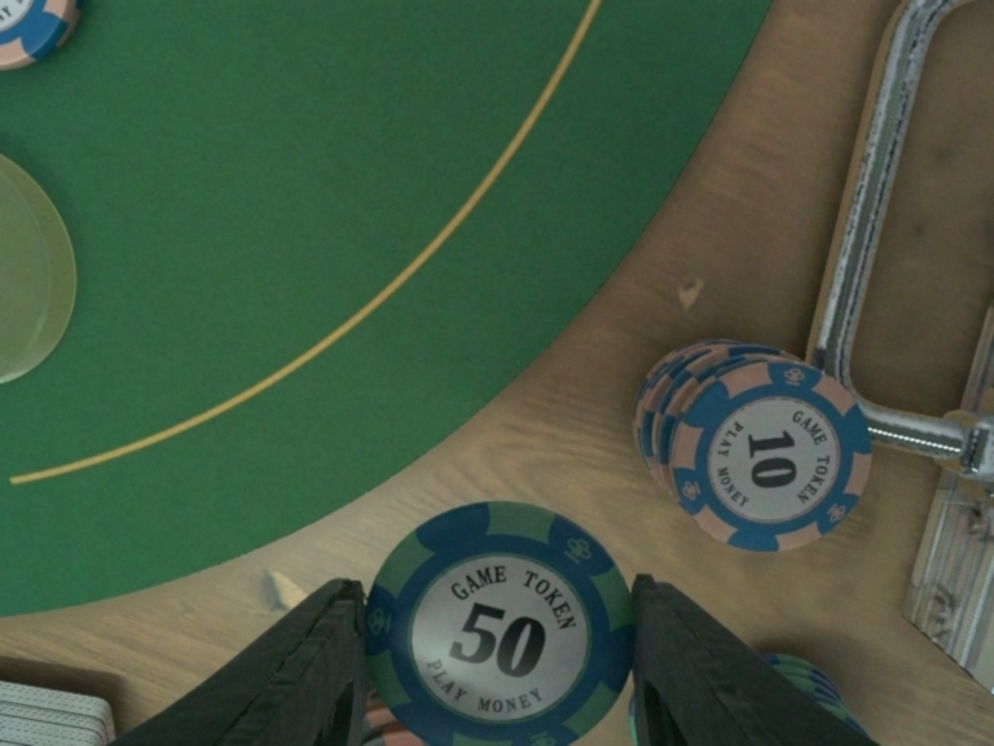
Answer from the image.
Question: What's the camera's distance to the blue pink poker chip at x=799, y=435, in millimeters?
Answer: Estimated at 122mm.

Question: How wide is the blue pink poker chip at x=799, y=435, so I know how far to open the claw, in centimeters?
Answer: Roughly 4.0cm.

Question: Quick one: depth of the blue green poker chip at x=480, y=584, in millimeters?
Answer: That's 87mm.

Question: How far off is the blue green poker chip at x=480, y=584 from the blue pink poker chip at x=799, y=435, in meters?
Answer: Around 0.074m, point to point.

